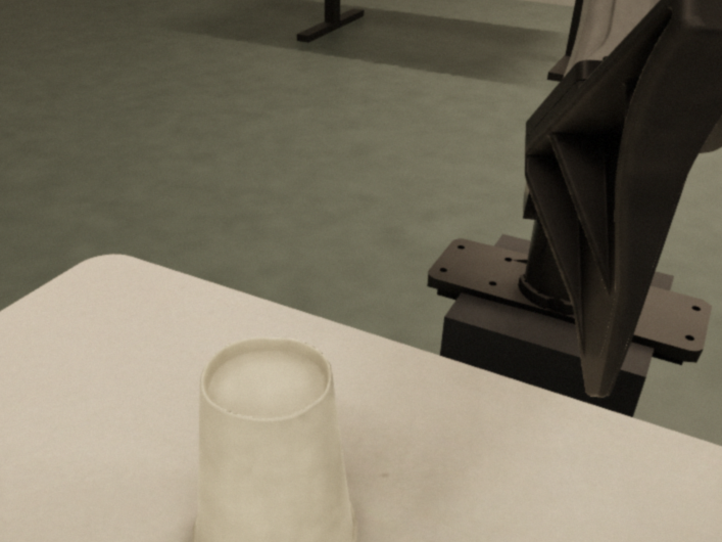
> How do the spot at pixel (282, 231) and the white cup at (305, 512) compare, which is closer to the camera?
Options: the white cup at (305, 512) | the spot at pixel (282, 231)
the white cup at (305, 512)
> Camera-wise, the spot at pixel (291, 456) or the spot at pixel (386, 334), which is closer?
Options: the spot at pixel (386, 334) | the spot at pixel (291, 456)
the spot at pixel (291, 456)
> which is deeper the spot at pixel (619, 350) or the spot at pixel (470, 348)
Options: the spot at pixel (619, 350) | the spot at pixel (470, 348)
the spot at pixel (470, 348)
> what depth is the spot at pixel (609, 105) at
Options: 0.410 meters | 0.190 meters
0.190 meters
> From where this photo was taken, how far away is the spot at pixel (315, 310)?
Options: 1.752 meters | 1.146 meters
1.752 meters
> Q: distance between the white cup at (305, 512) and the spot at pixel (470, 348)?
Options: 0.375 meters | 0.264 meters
0.264 meters
